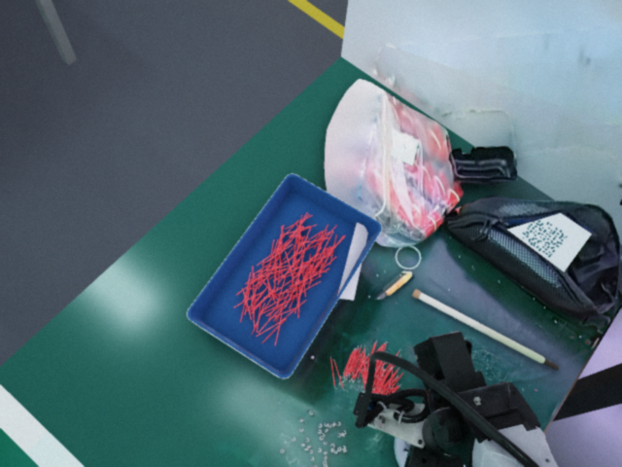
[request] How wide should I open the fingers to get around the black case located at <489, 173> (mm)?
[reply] 63
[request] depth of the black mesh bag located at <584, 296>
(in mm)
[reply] 887
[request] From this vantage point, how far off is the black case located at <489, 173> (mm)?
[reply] 978
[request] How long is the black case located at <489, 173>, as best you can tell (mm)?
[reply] 110
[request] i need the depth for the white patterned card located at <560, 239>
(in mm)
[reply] 903
